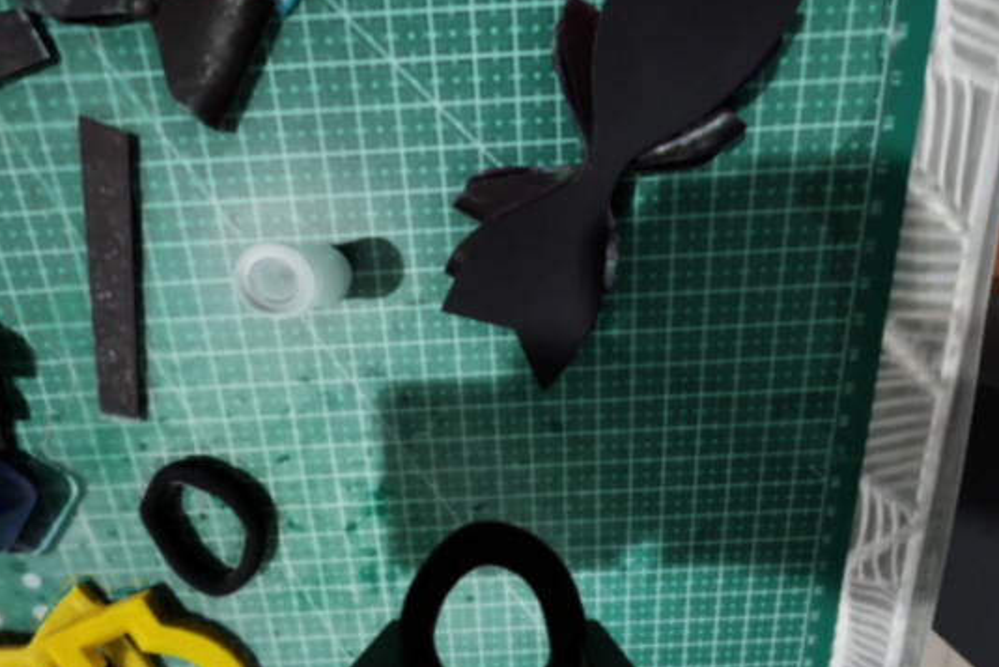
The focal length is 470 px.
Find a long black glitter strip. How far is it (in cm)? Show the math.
Pixel: (114, 210)
Endpoints: (103, 123), (124, 422)
Apparent size = sqrt((124 - 103)^2 + (422 - 123)^2) = 300 px
Actual size ≈ 8.0 cm
Distance from the camera = focal length * actual size / apparent size = 470 * 8.0 / 300 = 12.5 cm
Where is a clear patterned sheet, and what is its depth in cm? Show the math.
Pixel: (915, 423)
Endpoints: (879, 354), (959, 370)
Apparent size = sqrt((959 - 879)^2 + (370 - 354)^2) = 82 px
Actual size ≈ 2.5 cm
Distance from the camera = focal length * actual size / apparent size = 470 * 2.5 / 82 = 14.3 cm
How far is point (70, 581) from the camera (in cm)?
15.4
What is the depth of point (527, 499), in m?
0.148
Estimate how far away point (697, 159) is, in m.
0.116
